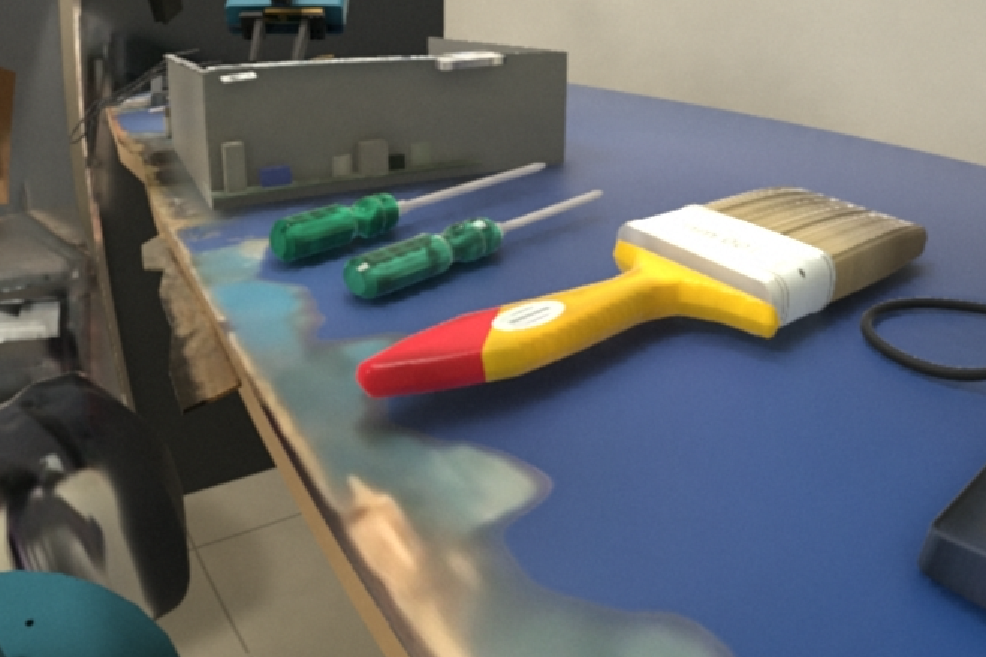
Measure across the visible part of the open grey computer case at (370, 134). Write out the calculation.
Actual size ≈ 9.4 cm
Opposite edges: (365, 58), (374, 186)
Apparent size = √((374 - 365)² + (186 - 58)²) = 128 px
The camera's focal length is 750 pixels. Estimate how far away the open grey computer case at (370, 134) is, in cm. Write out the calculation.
Depth = focal length · actual size / apparent size = 750 · 9.4 / 128 = 55.1 cm
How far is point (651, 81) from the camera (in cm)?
108.5
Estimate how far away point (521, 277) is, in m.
0.37
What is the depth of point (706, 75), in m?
1.00
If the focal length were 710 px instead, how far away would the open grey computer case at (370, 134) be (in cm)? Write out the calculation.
Depth = focal length · actual size / apparent size = 710 · 9.4 / 128 = 52.1 cm
